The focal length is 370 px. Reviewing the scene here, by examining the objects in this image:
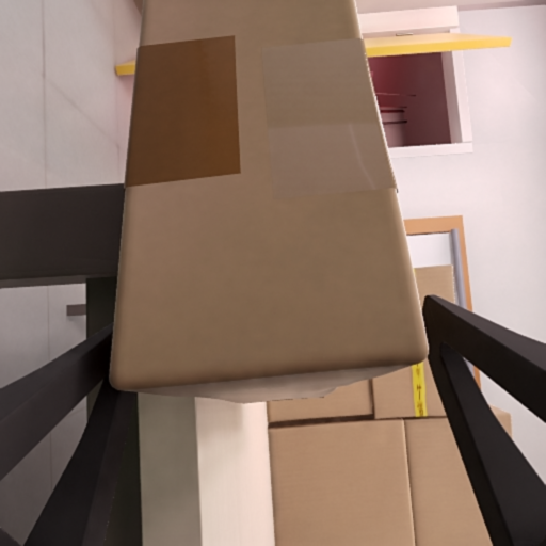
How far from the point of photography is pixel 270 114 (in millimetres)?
100

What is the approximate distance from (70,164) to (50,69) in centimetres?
33.2

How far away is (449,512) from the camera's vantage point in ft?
1.989

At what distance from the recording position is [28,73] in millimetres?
1214

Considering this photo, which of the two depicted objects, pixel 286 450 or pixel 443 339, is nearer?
pixel 443 339

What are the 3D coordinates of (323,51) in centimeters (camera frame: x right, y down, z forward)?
(1.5, -6.4, 10.7)

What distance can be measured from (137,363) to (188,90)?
76 millimetres

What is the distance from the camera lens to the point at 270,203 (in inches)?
3.58

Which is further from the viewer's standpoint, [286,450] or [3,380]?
[3,380]

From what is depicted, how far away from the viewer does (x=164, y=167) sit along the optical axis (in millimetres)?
96

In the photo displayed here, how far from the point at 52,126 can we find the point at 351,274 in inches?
62.16

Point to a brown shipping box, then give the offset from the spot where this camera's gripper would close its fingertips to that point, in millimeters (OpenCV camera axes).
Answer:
(288,190), offset (2, -36, -25)

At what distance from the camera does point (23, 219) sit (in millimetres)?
162

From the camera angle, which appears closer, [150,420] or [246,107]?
[246,107]

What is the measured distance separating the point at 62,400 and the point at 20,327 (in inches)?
49.00

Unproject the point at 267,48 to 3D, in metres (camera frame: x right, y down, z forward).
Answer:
(-0.002, -0.066, 0.109)

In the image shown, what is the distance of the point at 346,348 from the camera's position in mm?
78

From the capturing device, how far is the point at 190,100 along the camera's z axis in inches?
4.08
